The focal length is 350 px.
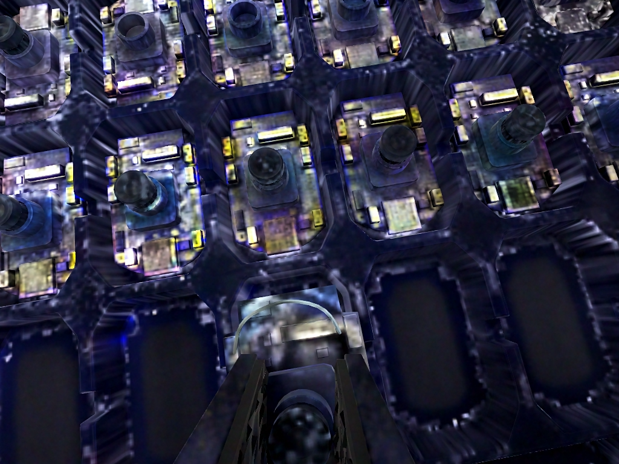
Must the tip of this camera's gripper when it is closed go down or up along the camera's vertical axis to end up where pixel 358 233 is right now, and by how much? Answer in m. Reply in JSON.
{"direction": "up", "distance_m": 0.040}

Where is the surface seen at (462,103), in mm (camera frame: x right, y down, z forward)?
(72, -60, 162)

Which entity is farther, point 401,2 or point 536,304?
point 401,2

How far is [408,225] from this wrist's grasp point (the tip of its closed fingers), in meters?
0.091

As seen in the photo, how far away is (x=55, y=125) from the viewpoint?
6.00 inches

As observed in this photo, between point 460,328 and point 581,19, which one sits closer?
point 460,328

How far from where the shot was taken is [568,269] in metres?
0.152

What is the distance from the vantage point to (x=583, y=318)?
0.148 metres

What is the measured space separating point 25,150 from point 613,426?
268mm

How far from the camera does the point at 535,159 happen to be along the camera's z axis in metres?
0.157

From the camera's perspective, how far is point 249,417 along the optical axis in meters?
0.061

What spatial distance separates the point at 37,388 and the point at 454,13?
0.826 ft

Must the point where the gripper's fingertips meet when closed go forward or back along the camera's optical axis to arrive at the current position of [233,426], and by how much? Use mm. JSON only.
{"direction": "back", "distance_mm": 27}

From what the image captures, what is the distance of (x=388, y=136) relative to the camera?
0.448 ft

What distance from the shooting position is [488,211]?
142mm

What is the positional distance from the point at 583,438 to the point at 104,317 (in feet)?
0.598

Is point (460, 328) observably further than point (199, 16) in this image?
No

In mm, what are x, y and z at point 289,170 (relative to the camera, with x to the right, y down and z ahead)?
(-9, -27, 151)

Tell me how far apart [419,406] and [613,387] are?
79mm

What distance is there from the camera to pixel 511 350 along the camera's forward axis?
5.12 inches

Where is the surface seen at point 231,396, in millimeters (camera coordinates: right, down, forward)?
(-14, 30, 63)

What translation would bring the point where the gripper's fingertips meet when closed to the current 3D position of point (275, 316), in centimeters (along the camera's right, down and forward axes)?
(-0.8, -1.6, 2.1)

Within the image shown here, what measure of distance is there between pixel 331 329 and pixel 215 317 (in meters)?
0.056

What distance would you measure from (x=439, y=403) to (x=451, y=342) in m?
0.025

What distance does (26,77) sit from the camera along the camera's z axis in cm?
16.3
